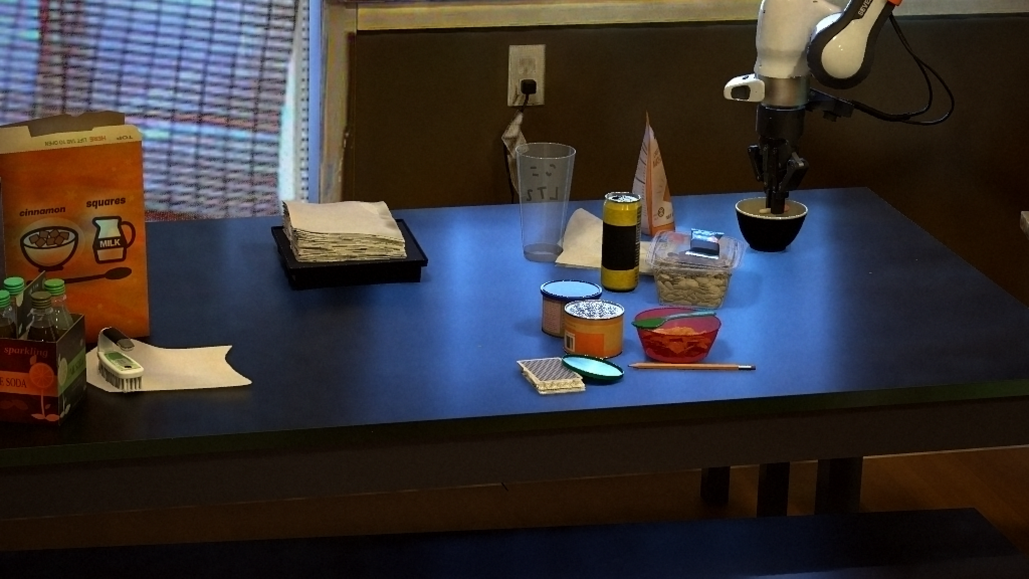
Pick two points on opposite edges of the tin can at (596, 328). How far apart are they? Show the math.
True size: about 8.1 cm
Opposite edges: (564, 328), (622, 329)
Size in the image = sqrt((622 - 564)^2 + (329 - 328)^2) = 58 px
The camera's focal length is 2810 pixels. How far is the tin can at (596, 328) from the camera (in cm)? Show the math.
Depth = focal length * true size / size in the image = 2810 * 8.1 / 58 = 392.4 cm
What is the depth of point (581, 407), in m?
3.741
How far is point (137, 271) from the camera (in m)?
3.931
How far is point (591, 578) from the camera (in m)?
3.921
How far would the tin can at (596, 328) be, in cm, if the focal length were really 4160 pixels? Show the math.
Depth = focal length * true size / size in the image = 4160 * 8.1 / 58 = 581.0 cm
